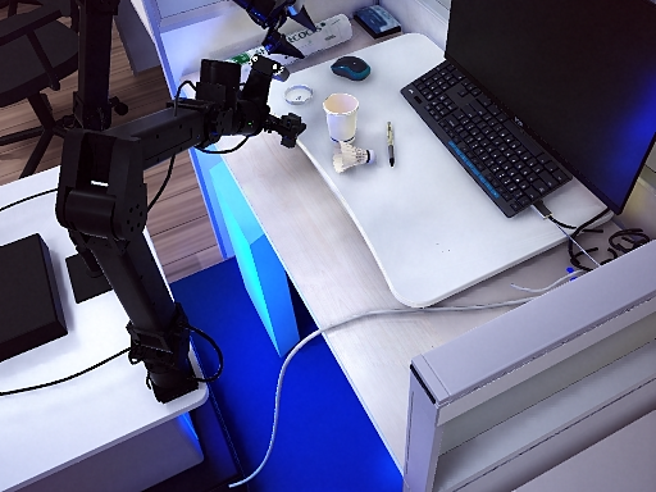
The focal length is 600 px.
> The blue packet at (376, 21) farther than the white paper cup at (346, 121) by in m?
Roughly 0.40 m.
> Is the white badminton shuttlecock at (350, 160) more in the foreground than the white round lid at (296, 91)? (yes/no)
Yes.
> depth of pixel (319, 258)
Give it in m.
Roughly 1.14 m.
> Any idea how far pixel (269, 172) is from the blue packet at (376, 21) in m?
Roughly 0.59 m.
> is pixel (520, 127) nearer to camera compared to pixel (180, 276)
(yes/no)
Yes.
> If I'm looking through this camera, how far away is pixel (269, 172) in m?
Roughly 1.30 m.
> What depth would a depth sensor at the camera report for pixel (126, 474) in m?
Roughly 1.39 m.
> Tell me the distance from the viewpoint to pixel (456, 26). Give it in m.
Roughly 1.22 m.
